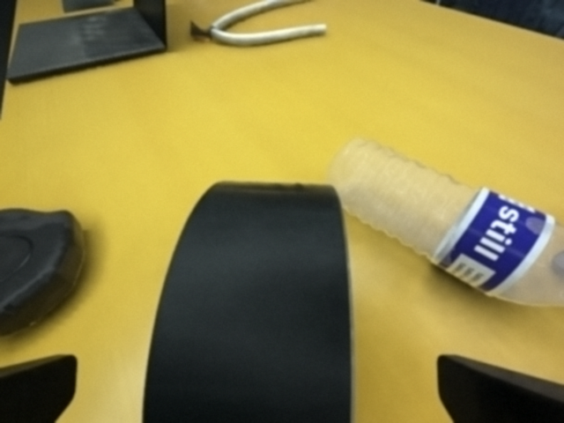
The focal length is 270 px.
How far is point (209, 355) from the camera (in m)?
0.06
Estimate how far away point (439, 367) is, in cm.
6.3
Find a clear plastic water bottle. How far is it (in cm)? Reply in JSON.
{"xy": [500, 241], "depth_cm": 15.4}
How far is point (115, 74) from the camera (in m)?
0.43
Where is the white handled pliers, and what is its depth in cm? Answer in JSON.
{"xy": [284, 33], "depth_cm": 50.0}
